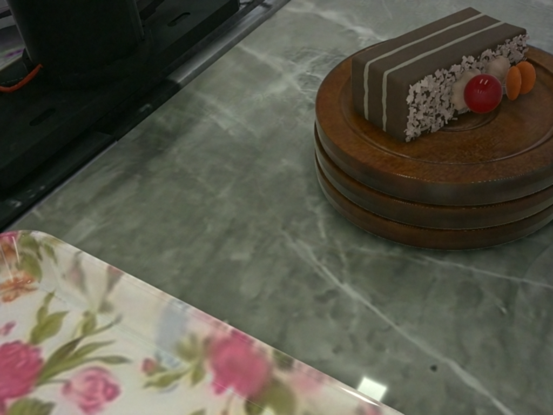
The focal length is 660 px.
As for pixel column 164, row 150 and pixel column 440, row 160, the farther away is pixel column 164, row 150.
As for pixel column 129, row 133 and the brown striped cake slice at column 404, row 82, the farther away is pixel column 129, row 133.
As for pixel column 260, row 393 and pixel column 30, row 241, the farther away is pixel column 30, row 241.
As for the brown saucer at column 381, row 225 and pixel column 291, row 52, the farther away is pixel column 291, row 52.
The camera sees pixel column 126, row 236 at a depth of 0.280 metres.
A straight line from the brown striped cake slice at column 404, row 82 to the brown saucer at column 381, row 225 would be 0.055 metres long.
